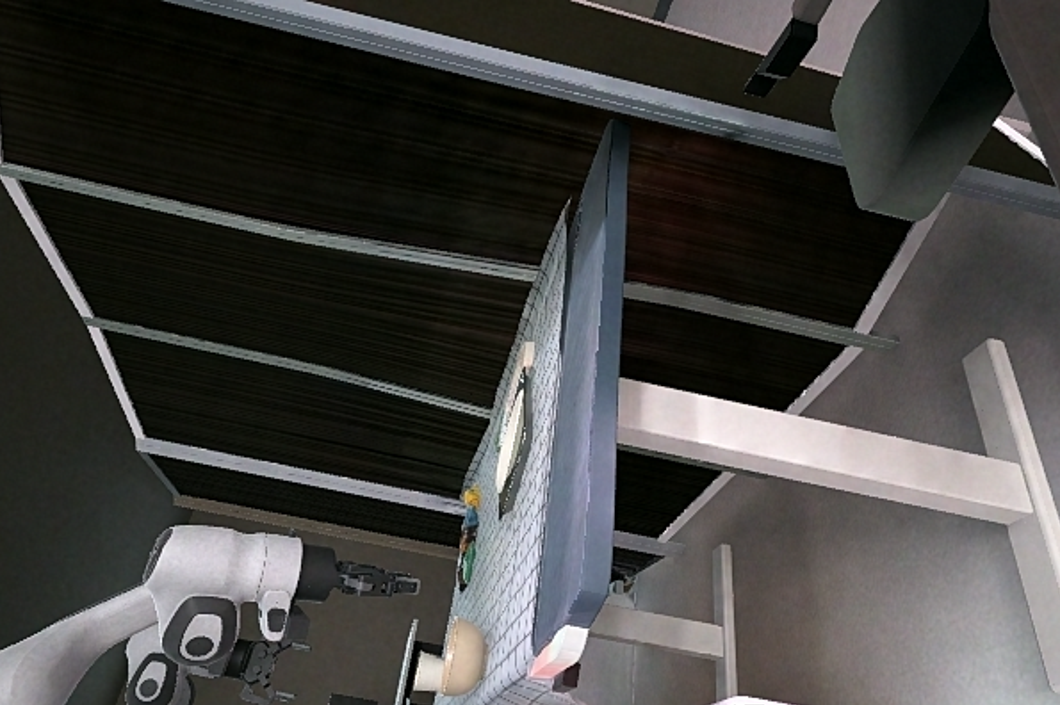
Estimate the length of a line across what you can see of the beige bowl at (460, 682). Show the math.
Actual span ~ 10.2 cm
Opposite edges: (459, 695), (473, 623)
Apparent span = sqrt((473 - 459)**2 + (695 - 623)**2) = 73 px
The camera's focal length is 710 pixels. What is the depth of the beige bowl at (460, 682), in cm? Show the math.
Depth = focal length * actual span / apparent span = 710 * 10.2 / 73 = 99.2 cm
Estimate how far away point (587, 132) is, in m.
1.257
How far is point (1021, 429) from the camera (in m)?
1.069
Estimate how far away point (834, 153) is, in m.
0.847
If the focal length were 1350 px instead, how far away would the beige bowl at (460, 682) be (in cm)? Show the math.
Depth = focal length * actual span / apparent span = 1350 * 10.2 / 73 = 188.6 cm
